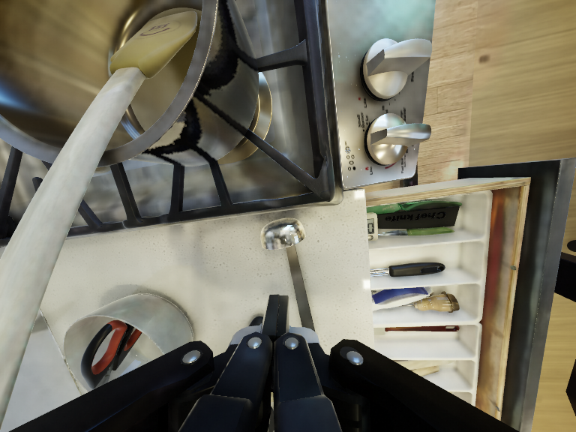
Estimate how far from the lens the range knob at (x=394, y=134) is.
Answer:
158 millimetres.
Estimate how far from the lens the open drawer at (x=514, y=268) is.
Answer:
284 millimetres.
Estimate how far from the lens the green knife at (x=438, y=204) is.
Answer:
345 millimetres.
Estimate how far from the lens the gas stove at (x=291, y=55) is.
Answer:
160 millimetres.
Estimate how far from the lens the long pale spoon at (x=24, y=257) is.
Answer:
63 millimetres.
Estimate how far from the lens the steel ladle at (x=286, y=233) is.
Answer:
185 millimetres.
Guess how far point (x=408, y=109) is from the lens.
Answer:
197 millimetres.
